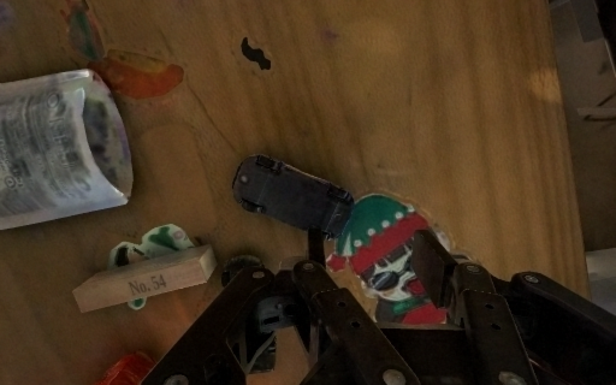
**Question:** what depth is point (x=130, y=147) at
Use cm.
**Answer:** About 19.4 cm.

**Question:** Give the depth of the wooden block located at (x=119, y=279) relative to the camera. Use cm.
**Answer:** About 18.4 cm.

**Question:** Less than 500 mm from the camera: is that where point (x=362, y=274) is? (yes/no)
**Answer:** Yes.

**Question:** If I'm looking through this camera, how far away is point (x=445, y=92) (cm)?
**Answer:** About 19.0 cm.

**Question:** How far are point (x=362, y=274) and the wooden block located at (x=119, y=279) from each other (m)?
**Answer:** About 0.146 m.

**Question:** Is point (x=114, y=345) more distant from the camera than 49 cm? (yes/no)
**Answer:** No.

